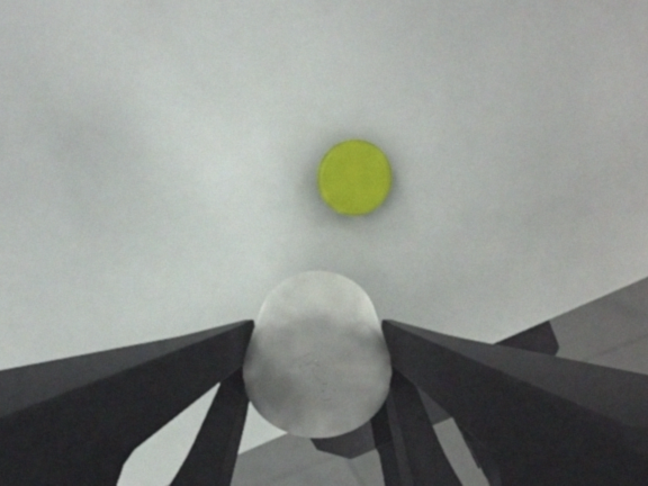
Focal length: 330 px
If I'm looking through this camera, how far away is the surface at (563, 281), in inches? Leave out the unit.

6.0

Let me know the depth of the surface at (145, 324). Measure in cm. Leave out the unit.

15.8

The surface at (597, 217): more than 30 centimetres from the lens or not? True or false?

False

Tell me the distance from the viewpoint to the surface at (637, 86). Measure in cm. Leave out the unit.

13.4

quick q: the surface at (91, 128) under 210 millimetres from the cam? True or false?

True

